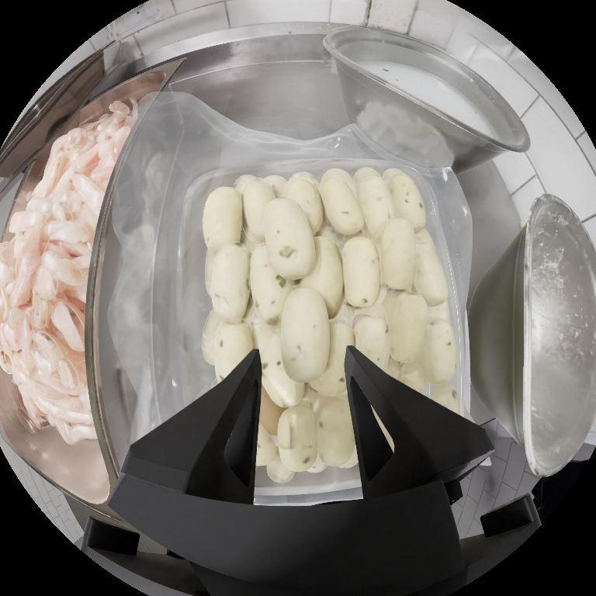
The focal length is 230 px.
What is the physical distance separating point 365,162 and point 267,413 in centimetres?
25.0

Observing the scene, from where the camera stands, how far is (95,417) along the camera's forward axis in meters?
0.096

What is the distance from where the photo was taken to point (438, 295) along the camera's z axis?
15.9 cm

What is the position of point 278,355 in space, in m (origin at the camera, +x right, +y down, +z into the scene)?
(-0.013, 0.039, 0.153)

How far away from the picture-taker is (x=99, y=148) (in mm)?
159

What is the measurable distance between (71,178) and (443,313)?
0.410 m

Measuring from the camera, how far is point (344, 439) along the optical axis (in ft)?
0.453

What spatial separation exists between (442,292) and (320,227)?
112mm

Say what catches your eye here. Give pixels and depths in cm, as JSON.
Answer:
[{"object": "cream dough ball", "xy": [285, 244], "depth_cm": 13.5}, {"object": "pale pink raw strip", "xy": [71, 415], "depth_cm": 13.8}]

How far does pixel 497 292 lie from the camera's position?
135mm

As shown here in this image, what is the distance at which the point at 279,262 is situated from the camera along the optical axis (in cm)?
13.8

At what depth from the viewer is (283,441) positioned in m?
0.141

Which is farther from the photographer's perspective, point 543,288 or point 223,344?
point 543,288

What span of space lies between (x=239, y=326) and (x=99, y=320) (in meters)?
0.108

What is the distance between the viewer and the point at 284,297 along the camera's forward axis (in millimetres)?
158

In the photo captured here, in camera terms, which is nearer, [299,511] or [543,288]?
[299,511]

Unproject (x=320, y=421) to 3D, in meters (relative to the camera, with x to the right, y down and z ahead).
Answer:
(0.016, 0.089, 0.148)
